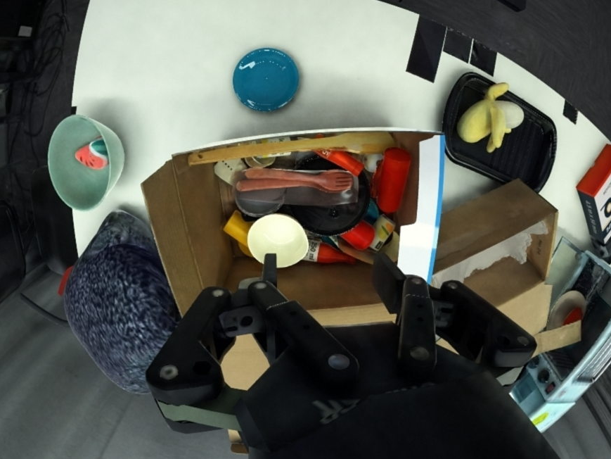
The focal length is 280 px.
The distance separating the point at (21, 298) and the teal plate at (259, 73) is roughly 1315 mm.
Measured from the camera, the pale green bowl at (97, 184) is 432 mm away.
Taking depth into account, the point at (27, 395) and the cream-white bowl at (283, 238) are 1120 mm apart.
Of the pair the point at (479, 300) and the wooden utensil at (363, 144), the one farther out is the wooden utensil at (363, 144).
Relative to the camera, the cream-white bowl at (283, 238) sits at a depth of 417 mm.
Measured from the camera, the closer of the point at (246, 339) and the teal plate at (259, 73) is the point at (246, 339).
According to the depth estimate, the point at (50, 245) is 870 mm from the camera.
